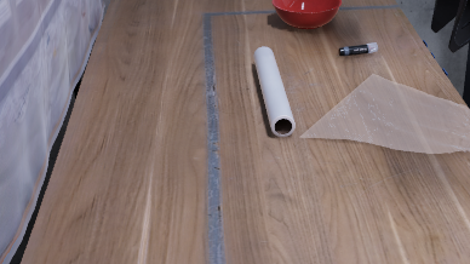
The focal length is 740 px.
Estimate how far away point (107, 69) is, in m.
1.50
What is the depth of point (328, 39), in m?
1.65
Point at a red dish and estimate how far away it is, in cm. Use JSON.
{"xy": [286, 6], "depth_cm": 176.3}
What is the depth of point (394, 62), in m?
1.53
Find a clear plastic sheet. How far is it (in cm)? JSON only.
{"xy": [423, 126], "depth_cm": 126.6}
